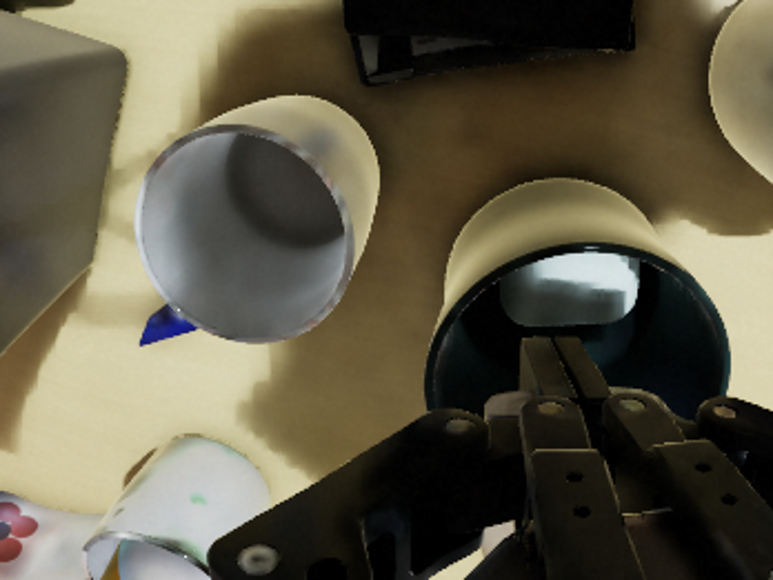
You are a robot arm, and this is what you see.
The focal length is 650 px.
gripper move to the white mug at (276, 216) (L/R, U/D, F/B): 3.8 inches to the left / 0.7 inches up / 4.9 inches forward
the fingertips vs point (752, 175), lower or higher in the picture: lower
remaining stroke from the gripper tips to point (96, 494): 6.7 inches
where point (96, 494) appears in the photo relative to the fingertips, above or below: below
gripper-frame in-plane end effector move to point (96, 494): 9.8 inches to the left / 6.9 inches down
